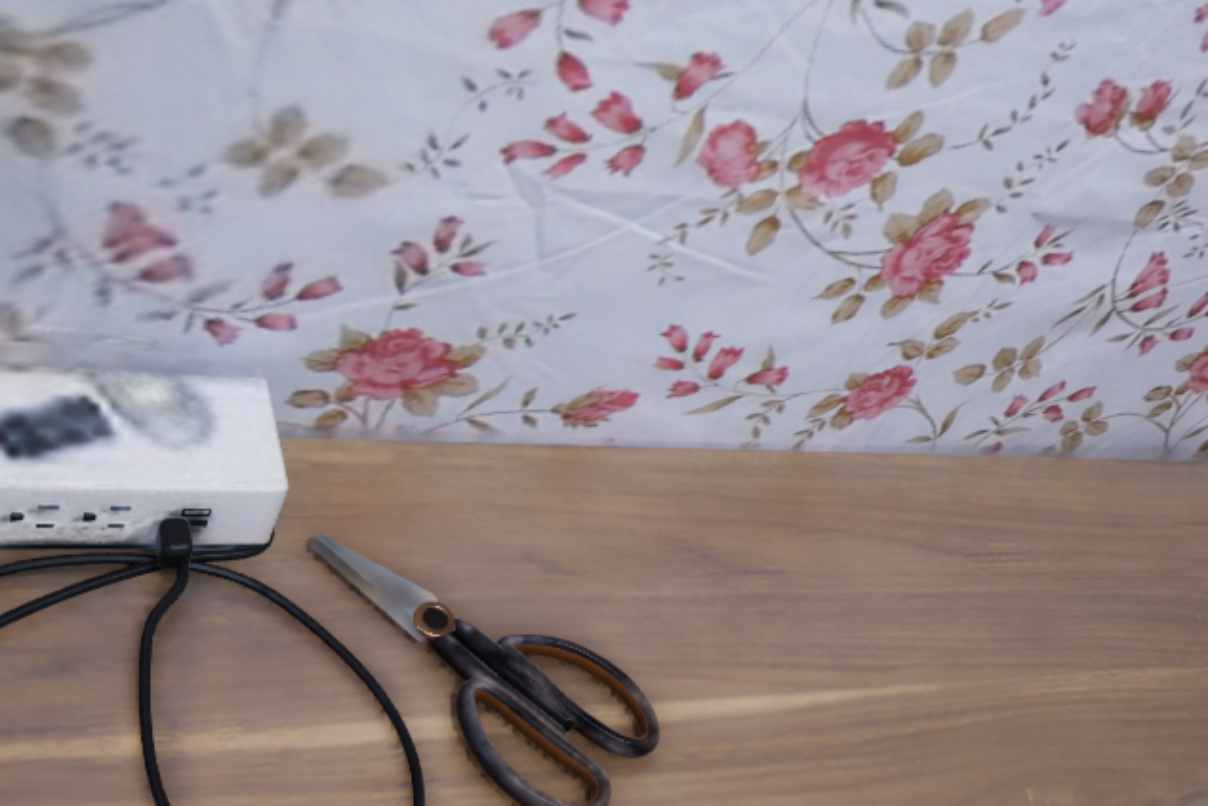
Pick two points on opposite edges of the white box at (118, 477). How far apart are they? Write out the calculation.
Actual size ≈ 8.3 cm
Opposite edges: (118, 369), (118, 548)
Size in pixels = 548 − 369 = 179 px
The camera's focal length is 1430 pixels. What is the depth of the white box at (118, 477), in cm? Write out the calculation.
Depth = focal length × actual size / size in pixels = 1430 × 8.3 / 179 = 66.3 cm
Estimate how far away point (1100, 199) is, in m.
0.800
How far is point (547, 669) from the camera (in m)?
0.708
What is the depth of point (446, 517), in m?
0.748
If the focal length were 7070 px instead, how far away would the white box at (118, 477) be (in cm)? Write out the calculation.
Depth = focal length × actual size / size in pixels = 7070 × 8.3 / 179 = 327.8 cm
